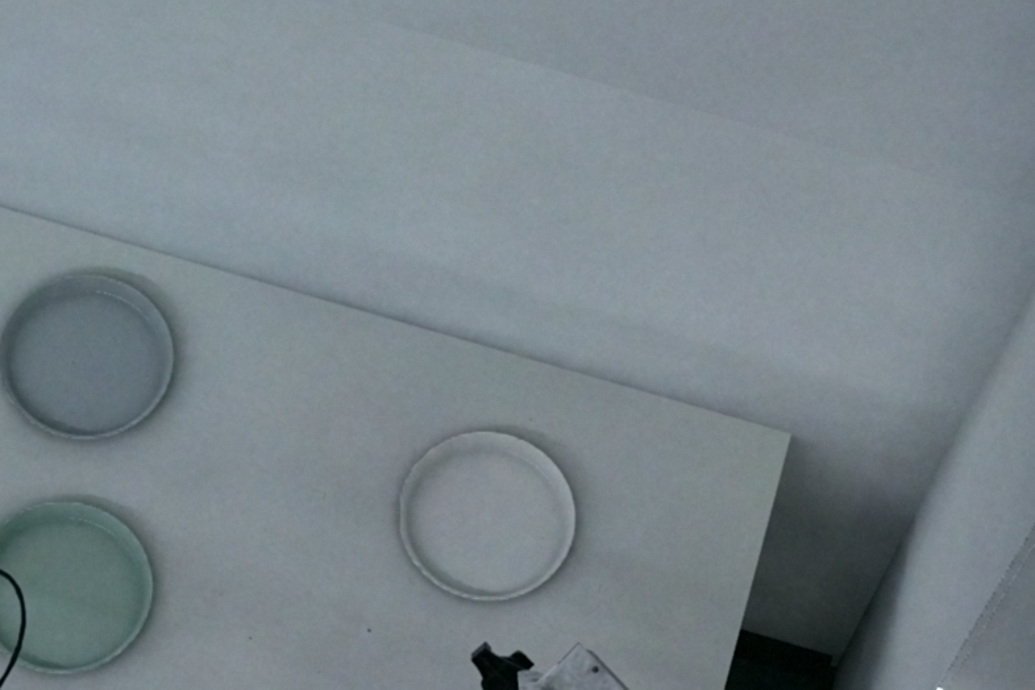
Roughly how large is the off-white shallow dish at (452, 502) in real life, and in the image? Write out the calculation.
True span ~ 18.3 cm
Opposite edges: (425, 454), (548, 577)
Apparent span = sqrt((548 - 425)**2 + (577 - 454)**2) = 174 px
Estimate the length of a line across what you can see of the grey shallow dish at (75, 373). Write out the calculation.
True span ~ 17.8 cm
Opposite edges: (85, 275), (85, 438)
Apparent span = 438 - 275 = 163 px
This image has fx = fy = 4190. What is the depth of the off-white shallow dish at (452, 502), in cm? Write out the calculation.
Depth = focal length * true span / apparent span = 4190 * 18.3 / 174 = 440.7 cm
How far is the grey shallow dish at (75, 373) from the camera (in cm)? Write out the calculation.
Depth = focal length * true span / apparent span = 4190 * 17.8 / 163 = 457.6 cm
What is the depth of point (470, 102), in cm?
391.8
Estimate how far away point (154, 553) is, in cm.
434.1
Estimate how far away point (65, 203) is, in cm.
443.1
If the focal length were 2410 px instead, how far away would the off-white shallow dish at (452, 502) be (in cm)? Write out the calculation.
Depth = focal length * true span / apparent span = 2410 * 18.3 / 174 = 253.5 cm
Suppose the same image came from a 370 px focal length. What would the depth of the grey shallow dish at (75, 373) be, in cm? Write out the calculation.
Depth = focal length * true span / apparent span = 370 * 17.8 / 163 = 40.4 cm
